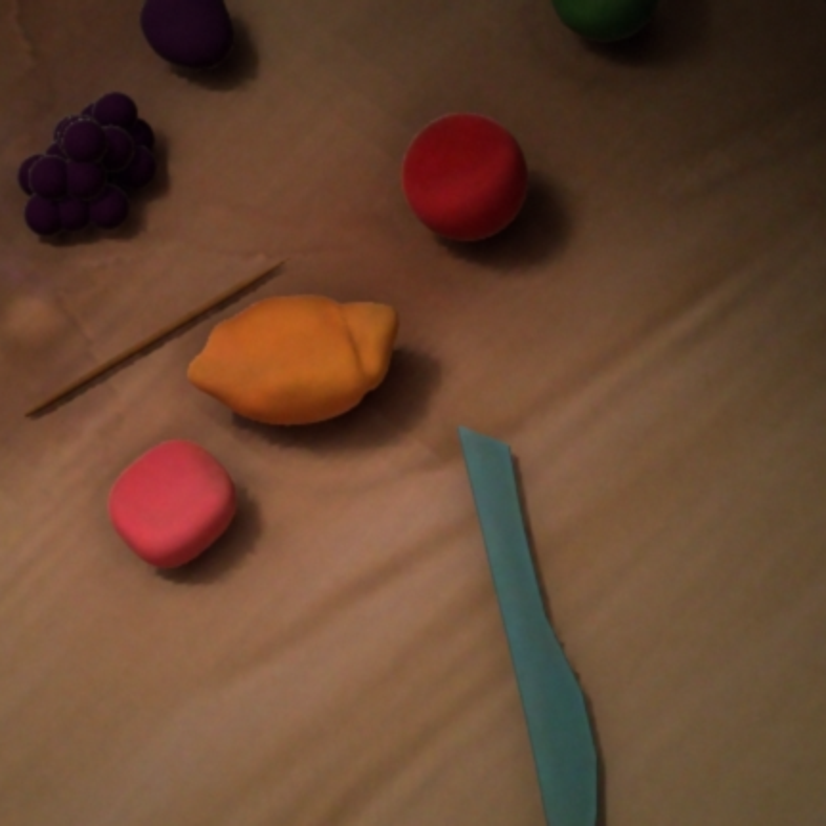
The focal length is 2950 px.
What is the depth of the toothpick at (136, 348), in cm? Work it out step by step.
Actual size ≈ 7.4 cm
Edge pixels: (25, 415), (290, 257)
Size in pixels = sqrt((290 - 25)^2 + (415 - 257)^2) = 309 px
Distance = focal length * actual size / size in pixels = 2950 * 7.4 / 309 = 70.6 cm
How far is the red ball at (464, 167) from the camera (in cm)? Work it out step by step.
Actual size ≈ 3.0 cm
Edge pixels: (464, 113), (464, 240)
Size in pixels = 240 - 113 = 127 px
Distance = focal length * actual size / size in pixels = 2950 * 3.0 / 127 = 69.7 cm
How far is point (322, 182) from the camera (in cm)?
71.1
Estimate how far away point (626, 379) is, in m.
0.689
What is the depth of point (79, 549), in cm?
66.7
